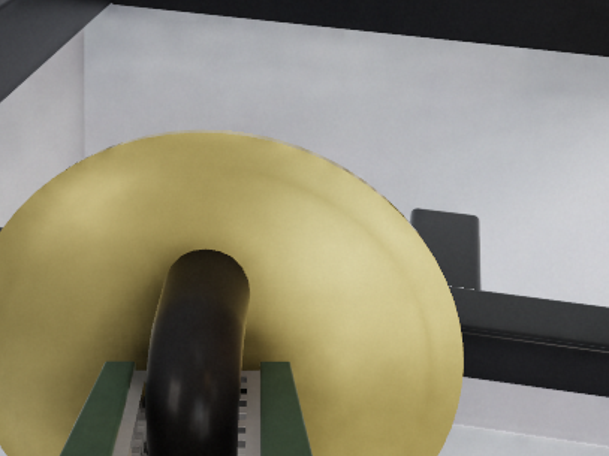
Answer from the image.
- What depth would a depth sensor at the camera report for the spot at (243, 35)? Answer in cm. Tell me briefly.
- Around 63.4 centimeters.
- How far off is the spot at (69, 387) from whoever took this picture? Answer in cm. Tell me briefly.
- Somewhere near 19.4 centimeters.
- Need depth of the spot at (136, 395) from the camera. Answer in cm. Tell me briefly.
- Maybe 16.9 centimeters.
